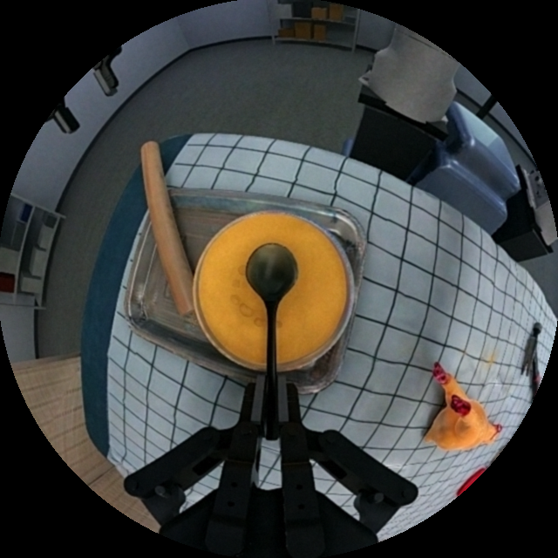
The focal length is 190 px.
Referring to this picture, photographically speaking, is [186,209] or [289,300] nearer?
[289,300]

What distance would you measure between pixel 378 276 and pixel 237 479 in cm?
19.7

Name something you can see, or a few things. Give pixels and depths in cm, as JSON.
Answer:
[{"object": "dark spoon", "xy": [263, 275], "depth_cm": 14.1}, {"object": "orange rubber chicken", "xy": [458, 403], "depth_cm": 8.8}, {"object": "wooden rolling pin", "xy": [179, 280], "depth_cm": 16.7}]

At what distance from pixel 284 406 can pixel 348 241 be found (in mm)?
155

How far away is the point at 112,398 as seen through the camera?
188 mm

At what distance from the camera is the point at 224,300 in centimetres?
14.4

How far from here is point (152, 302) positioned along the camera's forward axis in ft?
0.643

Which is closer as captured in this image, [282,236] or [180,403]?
[282,236]

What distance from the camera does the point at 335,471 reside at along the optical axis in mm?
61

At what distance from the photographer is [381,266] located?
181mm

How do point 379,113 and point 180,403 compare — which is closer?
point 180,403

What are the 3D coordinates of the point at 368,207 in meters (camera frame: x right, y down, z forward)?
(0.099, -0.080, 0.189)

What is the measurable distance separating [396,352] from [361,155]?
385mm

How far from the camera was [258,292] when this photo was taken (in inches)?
5.16

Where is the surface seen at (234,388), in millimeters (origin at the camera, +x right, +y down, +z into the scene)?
(-48, 116, 180)

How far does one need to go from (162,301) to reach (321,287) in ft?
0.572

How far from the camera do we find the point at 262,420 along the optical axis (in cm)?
8.0

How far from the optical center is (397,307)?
6.87 inches
